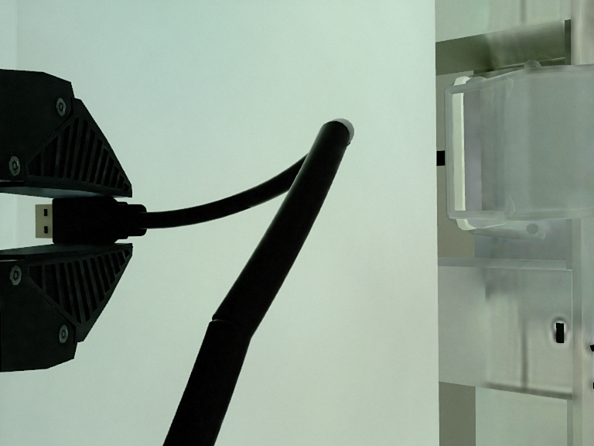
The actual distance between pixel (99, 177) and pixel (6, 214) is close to 120 mm.
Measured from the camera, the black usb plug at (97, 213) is 190 mm away.
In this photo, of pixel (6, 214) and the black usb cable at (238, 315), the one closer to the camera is the black usb cable at (238, 315).
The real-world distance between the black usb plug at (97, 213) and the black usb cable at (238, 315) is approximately 136 mm.
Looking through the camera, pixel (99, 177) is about 180 mm away.
